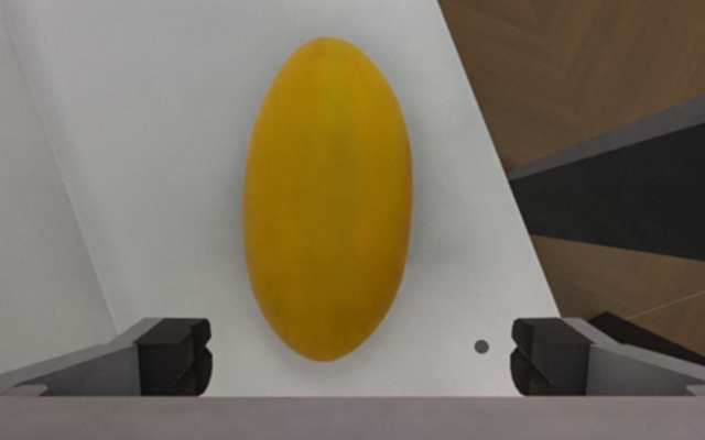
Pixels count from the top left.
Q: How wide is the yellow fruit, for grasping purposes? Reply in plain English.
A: Edge to edge, the yellow fruit spans 2.2 in.
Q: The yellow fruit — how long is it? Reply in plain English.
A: The span of the yellow fruit along its longest direction is 4.2 in.
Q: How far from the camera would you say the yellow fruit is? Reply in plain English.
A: The camera is separated from the yellow fruit by 4.6 in.
